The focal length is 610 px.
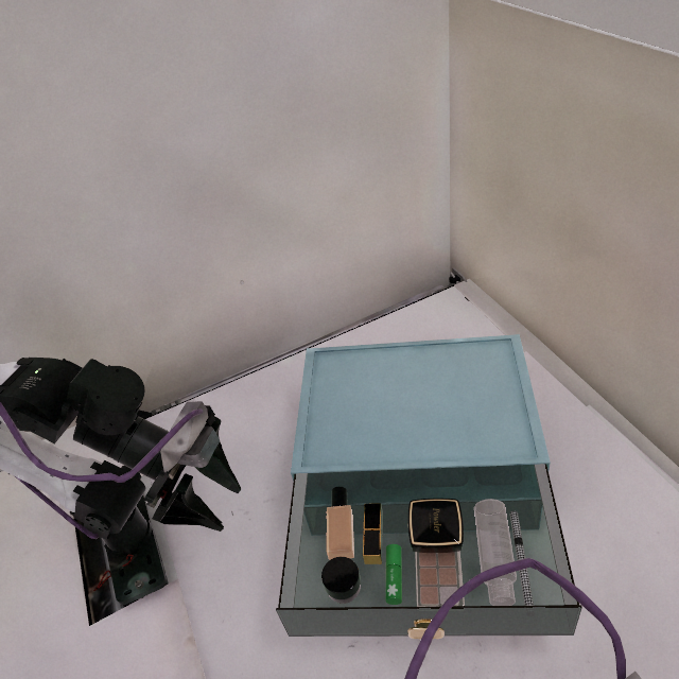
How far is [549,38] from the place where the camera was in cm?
81.5

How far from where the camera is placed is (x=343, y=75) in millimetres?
970

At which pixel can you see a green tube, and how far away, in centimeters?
(393, 589), 72.0 centimeters

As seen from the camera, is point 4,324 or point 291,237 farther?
point 291,237

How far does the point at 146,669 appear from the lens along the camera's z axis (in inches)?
31.14

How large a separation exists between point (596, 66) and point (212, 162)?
0.56 m

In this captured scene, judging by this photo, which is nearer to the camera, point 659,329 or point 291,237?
point 659,329

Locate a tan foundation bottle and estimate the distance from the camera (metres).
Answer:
(336,536), 0.776 metres

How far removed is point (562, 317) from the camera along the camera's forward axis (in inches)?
40.83

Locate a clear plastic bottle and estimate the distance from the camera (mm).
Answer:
(486, 530), 739 mm

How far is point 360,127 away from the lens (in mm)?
1039

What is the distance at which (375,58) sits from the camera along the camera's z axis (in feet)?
3.21

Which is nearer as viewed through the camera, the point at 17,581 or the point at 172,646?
the point at 172,646

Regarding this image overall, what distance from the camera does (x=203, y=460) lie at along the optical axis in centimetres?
63.6

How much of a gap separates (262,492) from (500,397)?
1.323ft

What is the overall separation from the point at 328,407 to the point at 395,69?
0.57 metres

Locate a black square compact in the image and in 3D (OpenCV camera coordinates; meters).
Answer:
(437,519), at (0.122, 0.223, 0.759)

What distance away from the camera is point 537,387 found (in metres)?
1.05

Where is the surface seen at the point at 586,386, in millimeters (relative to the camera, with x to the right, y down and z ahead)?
(420, 80, 1039)

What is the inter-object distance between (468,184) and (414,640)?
78.0 centimetres

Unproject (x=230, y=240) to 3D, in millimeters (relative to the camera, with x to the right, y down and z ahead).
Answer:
(-187, -171, 1051)
